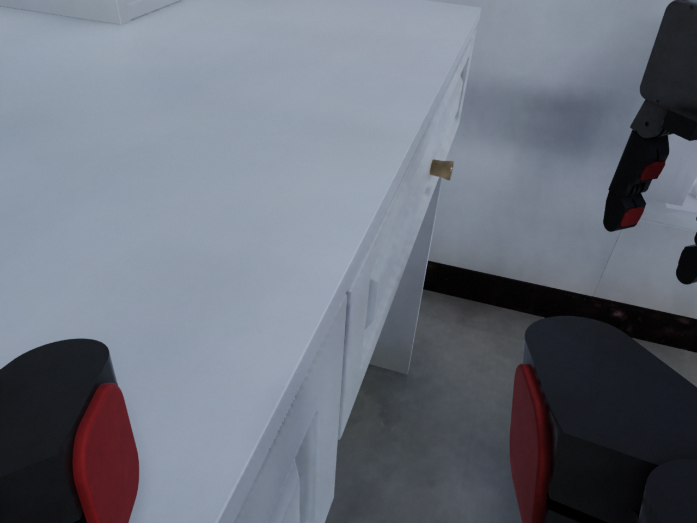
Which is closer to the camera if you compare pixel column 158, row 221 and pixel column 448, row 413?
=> pixel column 158, row 221
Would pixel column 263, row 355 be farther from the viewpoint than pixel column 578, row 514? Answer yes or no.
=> yes
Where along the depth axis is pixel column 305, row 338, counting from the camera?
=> 25.3 cm
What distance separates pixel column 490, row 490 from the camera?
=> 101.6 cm
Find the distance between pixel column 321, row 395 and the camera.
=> 30.7 cm
